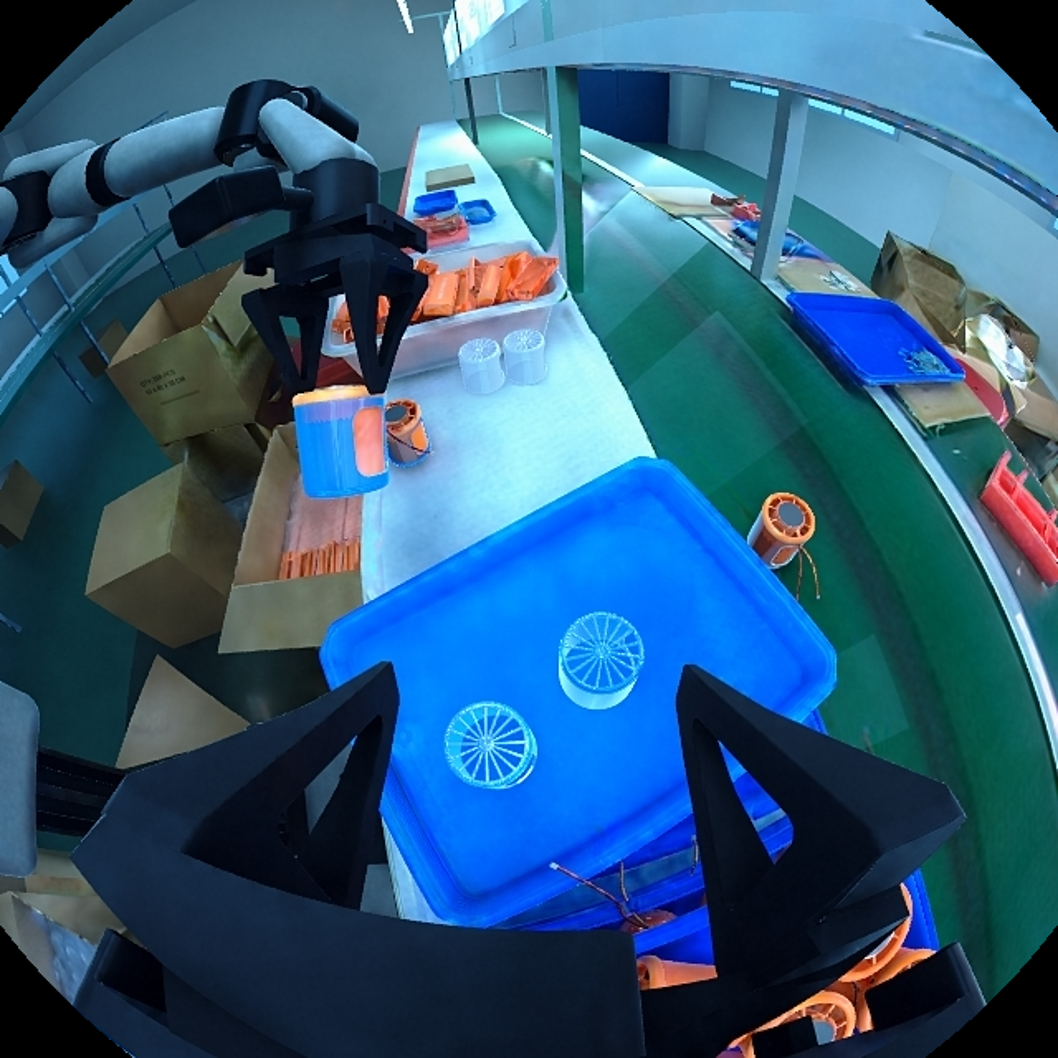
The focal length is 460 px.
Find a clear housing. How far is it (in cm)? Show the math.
Position in the image: (605, 700)
Endpoints: (558, 660), (644, 660)
Size in the image = 644 - 558 = 86 px
Physical size: about 5.3 cm
Distance = focal length * physical size / size in the image = 460 * 5.3 / 86 = 28.3 cm
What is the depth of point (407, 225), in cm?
21.0
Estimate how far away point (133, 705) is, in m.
1.088
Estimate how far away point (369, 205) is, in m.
0.179
